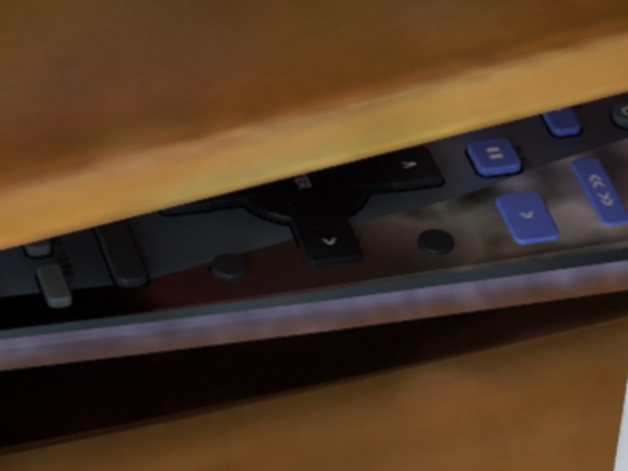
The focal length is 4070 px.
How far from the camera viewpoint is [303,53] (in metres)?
0.471

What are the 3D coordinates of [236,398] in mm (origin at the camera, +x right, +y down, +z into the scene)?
(-10, 21, 538)

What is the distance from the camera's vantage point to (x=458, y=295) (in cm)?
53.4

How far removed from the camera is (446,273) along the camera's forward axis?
53.5 centimetres

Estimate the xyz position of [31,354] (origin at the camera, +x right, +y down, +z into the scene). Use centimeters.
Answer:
(-3.6, 1.5, 52.1)

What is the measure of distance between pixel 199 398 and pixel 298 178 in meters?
0.033

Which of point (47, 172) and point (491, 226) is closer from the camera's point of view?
point (47, 172)

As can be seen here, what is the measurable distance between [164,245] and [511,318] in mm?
48

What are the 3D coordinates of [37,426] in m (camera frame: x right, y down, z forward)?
(-0.036, 0.025, 0.532)

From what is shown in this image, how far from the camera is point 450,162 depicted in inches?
21.75

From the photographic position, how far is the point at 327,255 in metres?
0.535

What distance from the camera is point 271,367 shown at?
537mm

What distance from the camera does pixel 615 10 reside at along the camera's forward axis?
47.7 centimetres

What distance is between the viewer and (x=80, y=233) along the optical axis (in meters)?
0.536

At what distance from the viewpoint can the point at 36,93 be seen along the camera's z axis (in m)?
0.465

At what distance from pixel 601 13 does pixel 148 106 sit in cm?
5.5

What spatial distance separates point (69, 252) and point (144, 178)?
0.075 metres

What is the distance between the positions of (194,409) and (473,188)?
0.049 metres

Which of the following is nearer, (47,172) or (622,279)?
(47,172)

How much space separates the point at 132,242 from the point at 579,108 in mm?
70
